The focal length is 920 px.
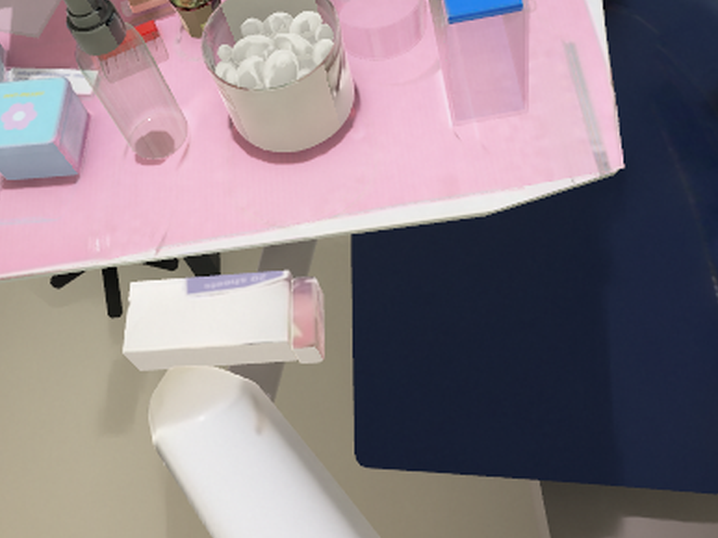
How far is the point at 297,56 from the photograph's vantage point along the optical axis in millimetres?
498

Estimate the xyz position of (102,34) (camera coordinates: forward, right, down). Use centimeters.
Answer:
(44.7, -12.4, -11.4)

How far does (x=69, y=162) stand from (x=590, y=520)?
0.754 metres

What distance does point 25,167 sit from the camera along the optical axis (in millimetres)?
527

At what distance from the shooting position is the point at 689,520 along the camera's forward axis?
3.354 ft

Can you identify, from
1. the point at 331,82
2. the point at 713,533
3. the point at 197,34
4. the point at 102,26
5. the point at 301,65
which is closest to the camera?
the point at 102,26

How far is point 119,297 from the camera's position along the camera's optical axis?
61.75 inches

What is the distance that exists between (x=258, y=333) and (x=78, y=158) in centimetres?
15.3

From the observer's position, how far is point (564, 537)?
1.035 metres

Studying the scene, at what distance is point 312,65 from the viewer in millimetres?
503

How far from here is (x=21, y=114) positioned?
51.6 cm

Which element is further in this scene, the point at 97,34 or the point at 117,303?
the point at 117,303

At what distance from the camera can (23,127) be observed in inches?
20.13

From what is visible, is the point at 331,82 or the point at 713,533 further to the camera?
the point at 713,533

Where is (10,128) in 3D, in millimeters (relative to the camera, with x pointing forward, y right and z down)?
(512, -193, -77)

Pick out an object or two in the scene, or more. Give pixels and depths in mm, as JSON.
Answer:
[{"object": "clear short cylinder", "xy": [364, 4], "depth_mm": 561}, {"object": "white box", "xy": [286, 329], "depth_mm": 486}, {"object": "clear pump spray bottle", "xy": [112, 73], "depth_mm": 463}, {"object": "light blue square box", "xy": [26, 140], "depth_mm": 507}]

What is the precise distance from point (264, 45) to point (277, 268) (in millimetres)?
133
